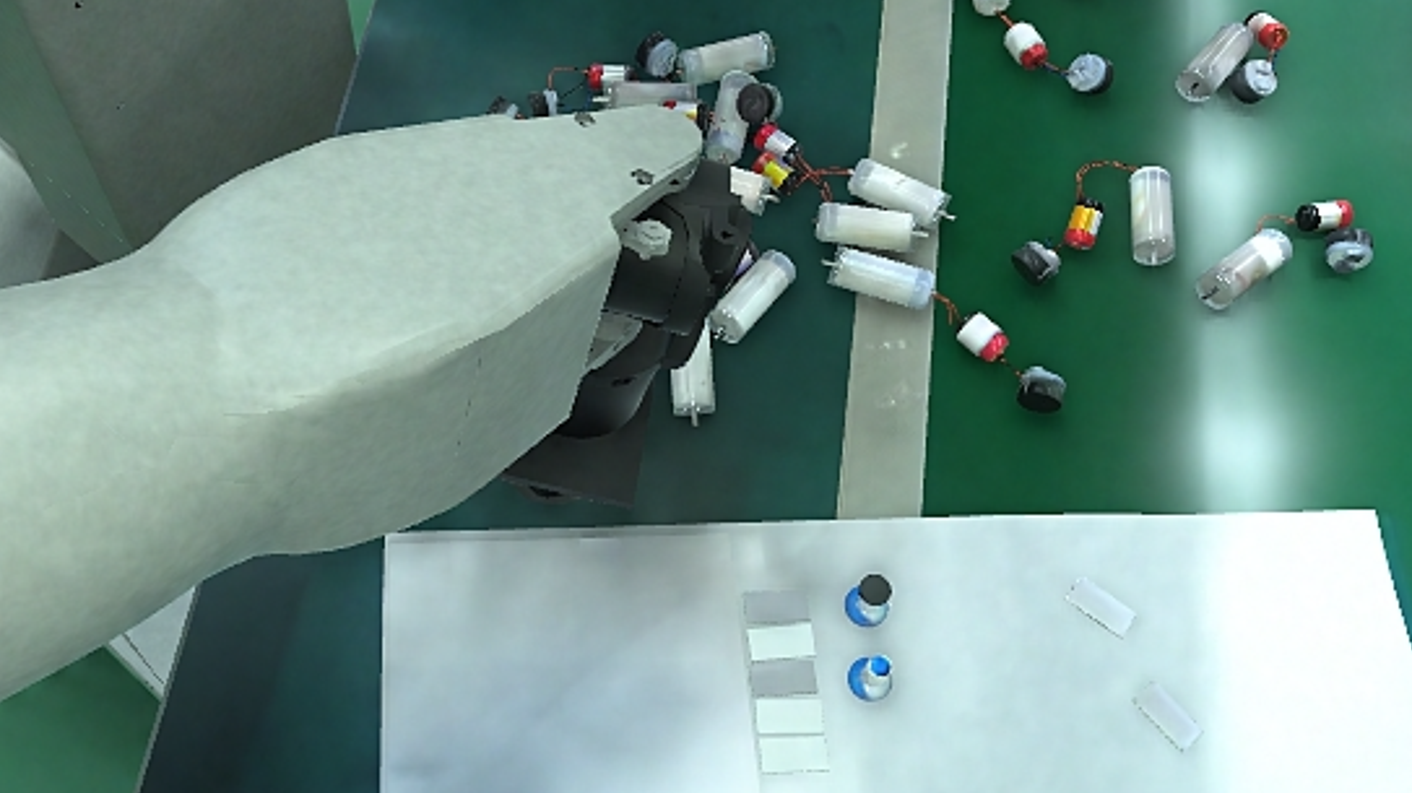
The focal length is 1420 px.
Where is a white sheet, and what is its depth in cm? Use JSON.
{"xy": [534, 718], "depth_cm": 63.7}
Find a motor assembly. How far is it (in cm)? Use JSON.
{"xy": [1218, 289], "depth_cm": 73.9}
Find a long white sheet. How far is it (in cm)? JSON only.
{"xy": [989, 669], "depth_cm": 65.0}
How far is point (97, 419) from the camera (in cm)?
34.9
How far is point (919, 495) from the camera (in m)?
0.693
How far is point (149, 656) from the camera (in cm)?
115.9
